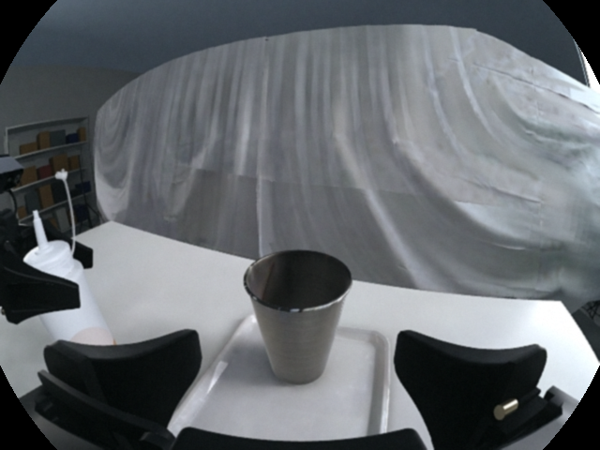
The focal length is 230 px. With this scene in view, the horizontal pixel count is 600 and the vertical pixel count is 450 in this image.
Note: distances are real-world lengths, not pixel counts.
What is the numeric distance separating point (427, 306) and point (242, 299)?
295 mm

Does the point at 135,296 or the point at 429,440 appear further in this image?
the point at 135,296

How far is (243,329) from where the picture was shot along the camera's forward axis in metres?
0.27

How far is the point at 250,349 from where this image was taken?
242mm

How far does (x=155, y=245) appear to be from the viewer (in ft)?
1.68

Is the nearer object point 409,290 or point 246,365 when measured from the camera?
point 246,365

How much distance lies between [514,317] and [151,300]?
2.008ft

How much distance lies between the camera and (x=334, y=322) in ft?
0.54

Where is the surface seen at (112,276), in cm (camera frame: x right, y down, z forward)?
(-39.8, 10.9, 36.3)

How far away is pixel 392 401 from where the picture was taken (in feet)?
0.56

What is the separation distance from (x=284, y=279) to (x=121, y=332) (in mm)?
266

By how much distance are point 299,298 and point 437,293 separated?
0.853 ft

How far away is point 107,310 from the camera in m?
0.27

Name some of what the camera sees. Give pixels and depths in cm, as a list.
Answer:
- steel cup (296, 348): 16.2 cm

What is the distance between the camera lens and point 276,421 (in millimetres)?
155

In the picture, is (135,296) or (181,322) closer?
(181,322)

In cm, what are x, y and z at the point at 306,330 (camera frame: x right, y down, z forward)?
(0.4, 7.6, 15.2)

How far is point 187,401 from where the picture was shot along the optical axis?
157mm
